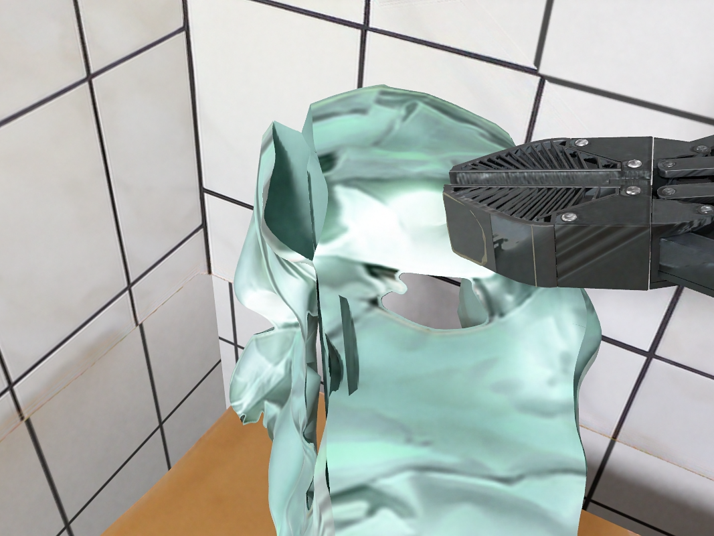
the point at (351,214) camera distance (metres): 0.282
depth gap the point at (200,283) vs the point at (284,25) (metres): 0.333
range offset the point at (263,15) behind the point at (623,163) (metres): 0.672
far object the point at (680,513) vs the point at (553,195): point at (680,513)
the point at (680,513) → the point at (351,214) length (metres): 0.989
